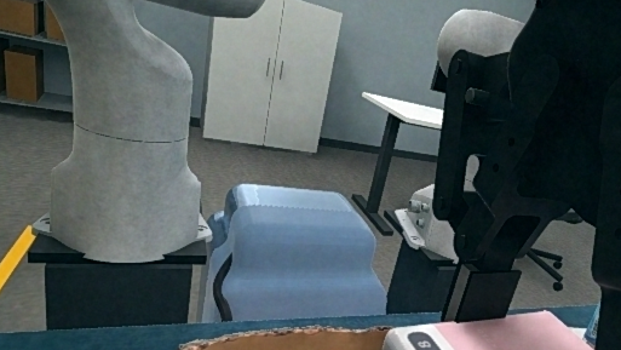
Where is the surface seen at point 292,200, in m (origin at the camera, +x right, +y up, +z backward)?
(-0.022, -0.046, -0.772)

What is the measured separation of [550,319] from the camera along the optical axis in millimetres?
145

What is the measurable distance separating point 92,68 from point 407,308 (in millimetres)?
568

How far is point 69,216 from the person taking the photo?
0.569 m

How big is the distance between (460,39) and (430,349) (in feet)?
1.875

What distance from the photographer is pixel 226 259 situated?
2.231 feet

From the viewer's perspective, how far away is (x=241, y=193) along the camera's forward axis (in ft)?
2.532

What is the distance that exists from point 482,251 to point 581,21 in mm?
71

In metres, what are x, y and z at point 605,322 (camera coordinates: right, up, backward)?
(0.066, -0.033, -0.083)

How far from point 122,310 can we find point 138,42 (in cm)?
30.5

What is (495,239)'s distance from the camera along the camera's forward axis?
133mm

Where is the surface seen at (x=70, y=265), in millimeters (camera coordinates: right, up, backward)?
(-250, -105, -557)

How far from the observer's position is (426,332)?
0.425 feet

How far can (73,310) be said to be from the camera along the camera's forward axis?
0.570 meters

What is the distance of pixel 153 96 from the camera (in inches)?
20.76

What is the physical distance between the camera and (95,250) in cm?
55.9

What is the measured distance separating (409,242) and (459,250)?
2.023ft
